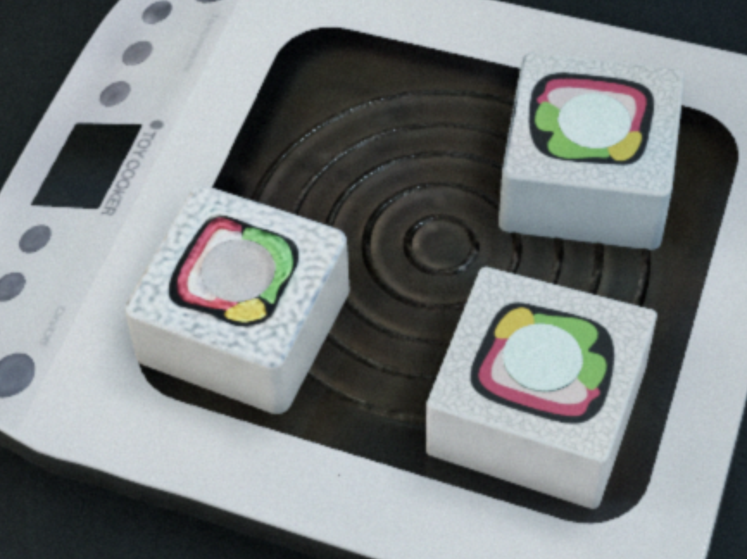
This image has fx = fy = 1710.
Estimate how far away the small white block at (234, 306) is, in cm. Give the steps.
Physical span ≈ 4.2 cm
Edges: (203, 388), (272, 207)
Span in pixels = √((272 − 203)² + (388 − 207)²) = 194 px
Distance from the camera = focal length × physical span / span in pixels = 1710 × 4.2 / 194 = 37.0 cm
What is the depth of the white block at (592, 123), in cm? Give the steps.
Physical span ≈ 4.2 cm
Edges: (580, 241), (600, 60)
Span in pixels = √((600 − 580)² + (241 − 60)²) = 182 px
Distance from the camera = focal length × physical span / span in pixels = 1710 × 4.2 / 182 = 39.5 cm
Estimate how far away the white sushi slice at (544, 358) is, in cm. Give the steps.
Physical span ≈ 4.1 cm
Edges: (504, 479), (568, 288)
Span in pixels = √((568 − 504)² + (479 − 288)²) = 201 px
Distance from the camera = focal length × physical span / span in pixels = 1710 × 4.1 / 201 = 34.9 cm
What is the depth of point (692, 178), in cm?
39.3
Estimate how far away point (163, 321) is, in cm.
36.1
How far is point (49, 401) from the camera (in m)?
0.376
